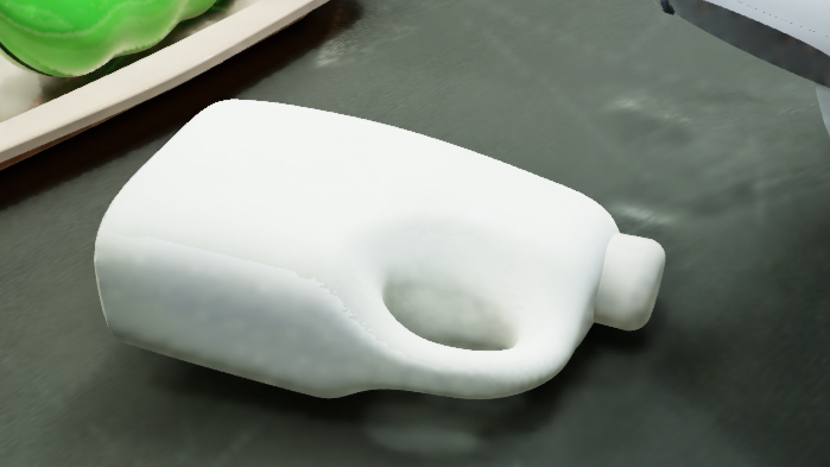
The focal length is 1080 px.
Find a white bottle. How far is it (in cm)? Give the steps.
Location: (273, 227)
Edges: (116, 196), (591, 326)
Size in the image = sqrt((591 - 116)^2 + (326 - 196)^2) = 492 px
Physical size: about 6.3 cm
Distance = focal length * physical size / size in the image = 1080 * 6.3 / 492 = 13.8 cm
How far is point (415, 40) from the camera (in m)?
0.24
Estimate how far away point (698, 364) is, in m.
0.14
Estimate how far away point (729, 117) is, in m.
0.19
